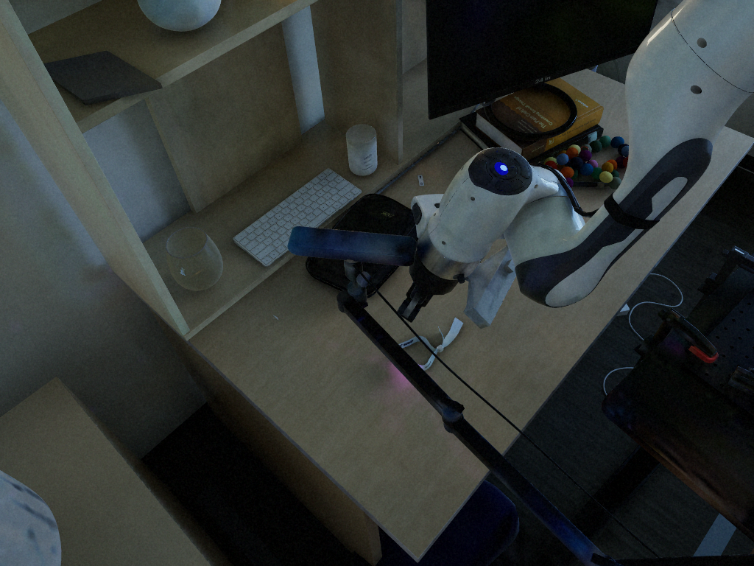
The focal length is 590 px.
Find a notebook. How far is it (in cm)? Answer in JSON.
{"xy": [81, 72], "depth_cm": 76.2}
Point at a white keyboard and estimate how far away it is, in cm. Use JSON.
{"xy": [333, 187], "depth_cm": 128.0}
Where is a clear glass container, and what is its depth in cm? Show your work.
Position in the image: (184, 258)
Edges: (179, 229), (208, 288)
Span in the image = √((208 − 179)² + (288 − 229)²) = 66 px
Actual span ≈ 12.0 cm
Depth = focal length × actual span ÷ span in the image = 590 × 12.0 ÷ 66 = 107.3 cm
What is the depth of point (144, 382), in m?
1.496
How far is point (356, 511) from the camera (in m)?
1.087
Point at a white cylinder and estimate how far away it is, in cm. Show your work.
Position in the image: (356, 135)
Edges: (361, 124), (361, 175)
Span in the image = 175 − 124 = 51 px
Actual span ≈ 10.8 cm
Depth = focal length × actual span ÷ span in the image = 590 × 10.8 ÷ 51 = 124.9 cm
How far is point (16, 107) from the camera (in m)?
0.816
